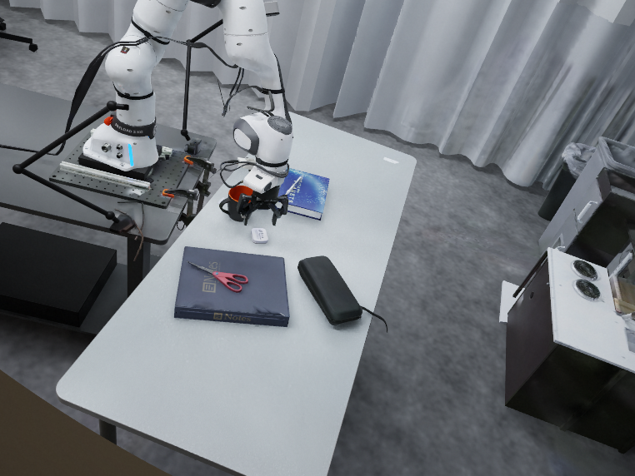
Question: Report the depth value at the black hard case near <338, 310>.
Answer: about 4.6 feet

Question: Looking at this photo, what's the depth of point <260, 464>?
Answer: about 3.6 feet

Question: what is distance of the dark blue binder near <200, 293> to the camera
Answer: about 4.5 feet

